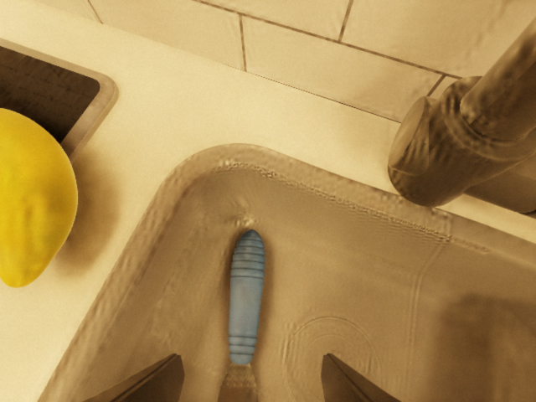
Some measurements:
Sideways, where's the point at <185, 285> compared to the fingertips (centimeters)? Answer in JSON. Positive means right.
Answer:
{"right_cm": -5.0}
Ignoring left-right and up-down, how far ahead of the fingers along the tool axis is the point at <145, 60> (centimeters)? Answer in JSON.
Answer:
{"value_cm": 13.5}
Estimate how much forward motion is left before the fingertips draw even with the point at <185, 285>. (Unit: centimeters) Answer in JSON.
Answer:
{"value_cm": 8.8}
